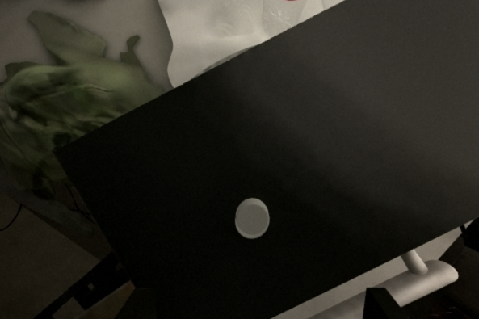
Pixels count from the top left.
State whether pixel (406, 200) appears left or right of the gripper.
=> Right.
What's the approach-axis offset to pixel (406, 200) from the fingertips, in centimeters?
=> It's 6.0 centimeters.
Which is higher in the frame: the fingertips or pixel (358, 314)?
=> In the frame, the fingertips appear higher than pixel (358, 314).
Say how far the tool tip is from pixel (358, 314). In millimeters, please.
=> Estimated at 125 millimeters.
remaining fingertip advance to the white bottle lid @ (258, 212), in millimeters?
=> 50 millimeters along the approach axis.
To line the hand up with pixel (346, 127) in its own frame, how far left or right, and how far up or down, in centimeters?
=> It's 6.8 centimeters right and 7.1 centimeters up.
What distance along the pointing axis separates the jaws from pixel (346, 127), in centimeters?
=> Approx. 6.5 centimeters.
